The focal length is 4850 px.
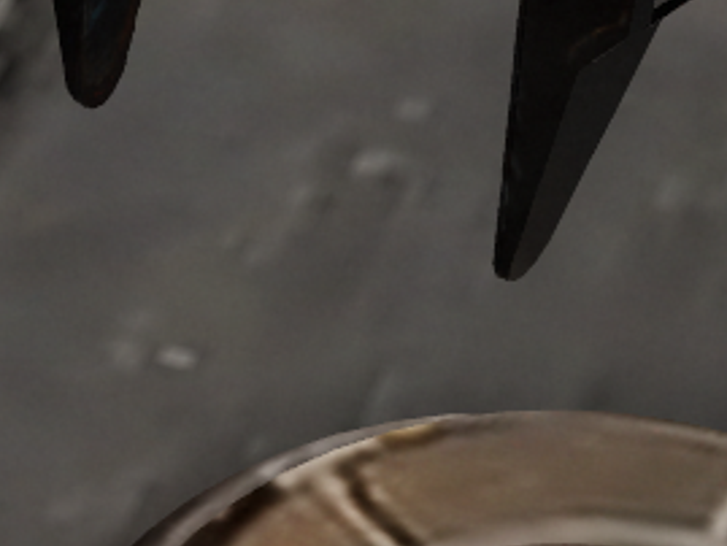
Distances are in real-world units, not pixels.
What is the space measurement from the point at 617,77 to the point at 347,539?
76 millimetres

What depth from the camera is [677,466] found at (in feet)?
1.78

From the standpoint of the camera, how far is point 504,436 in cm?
54.6

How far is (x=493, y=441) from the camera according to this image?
545 millimetres

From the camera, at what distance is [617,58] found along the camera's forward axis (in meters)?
0.48

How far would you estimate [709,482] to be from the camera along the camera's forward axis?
0.54 m

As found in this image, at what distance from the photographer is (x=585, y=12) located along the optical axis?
0.47 meters

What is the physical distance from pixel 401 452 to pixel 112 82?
0.06 metres

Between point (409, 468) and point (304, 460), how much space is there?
0.66 inches

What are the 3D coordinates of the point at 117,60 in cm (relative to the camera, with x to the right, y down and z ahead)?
(-2.6, -2.2, 51.2)

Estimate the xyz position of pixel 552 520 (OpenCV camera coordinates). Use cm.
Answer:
(2.1, 2.7, 53.6)

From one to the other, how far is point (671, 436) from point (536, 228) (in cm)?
6.5

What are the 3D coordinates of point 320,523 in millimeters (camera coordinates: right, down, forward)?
(-5, 28, 536)

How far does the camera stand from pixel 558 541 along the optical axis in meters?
0.53

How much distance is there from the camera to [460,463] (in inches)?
21.36

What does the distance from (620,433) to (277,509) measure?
1.58 inches

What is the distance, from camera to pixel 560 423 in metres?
0.55

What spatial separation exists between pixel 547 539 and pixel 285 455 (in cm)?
3.7
